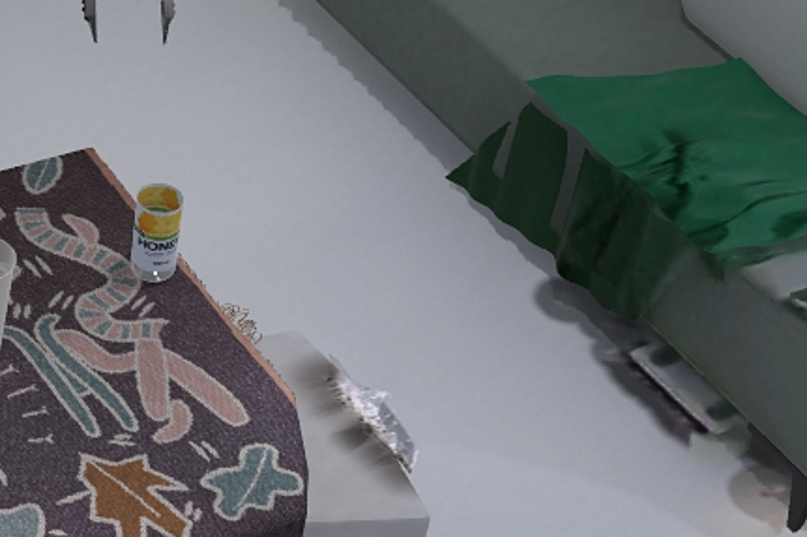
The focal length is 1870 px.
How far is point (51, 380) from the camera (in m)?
2.26
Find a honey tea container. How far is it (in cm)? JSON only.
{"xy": [146, 262], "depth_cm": 239.7}
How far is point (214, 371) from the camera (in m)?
2.33
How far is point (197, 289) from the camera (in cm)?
243.6
